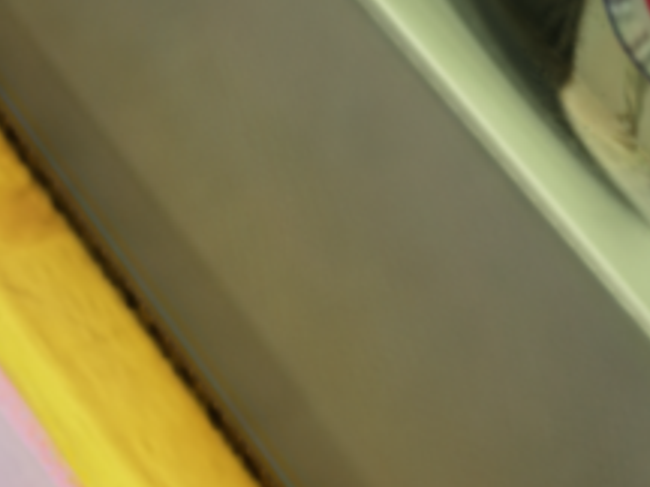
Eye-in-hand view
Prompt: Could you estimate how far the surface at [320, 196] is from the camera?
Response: The depth is 10.1 in.

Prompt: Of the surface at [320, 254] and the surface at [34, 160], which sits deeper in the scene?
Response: The surface at [34, 160] is the farther one.

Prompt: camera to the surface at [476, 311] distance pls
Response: The camera is 9.4 in from the surface at [476, 311].

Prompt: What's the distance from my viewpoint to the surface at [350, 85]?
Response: It's roughly 9.8 in from the lens.

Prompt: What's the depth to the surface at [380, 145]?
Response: Roughly 9.7 in from the viewpoint.

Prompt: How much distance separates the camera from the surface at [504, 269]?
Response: Roughly 9.2 in from the viewpoint.

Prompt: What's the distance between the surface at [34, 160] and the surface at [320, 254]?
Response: approx 3.2 in

